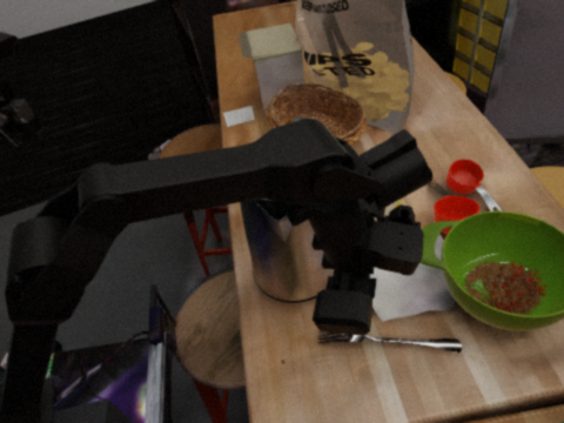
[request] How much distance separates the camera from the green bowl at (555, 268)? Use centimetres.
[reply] Around 64.9 cm.
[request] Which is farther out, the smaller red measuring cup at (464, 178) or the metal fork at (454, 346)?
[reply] The smaller red measuring cup.
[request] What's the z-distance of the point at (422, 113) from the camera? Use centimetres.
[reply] Around 102.7 cm.
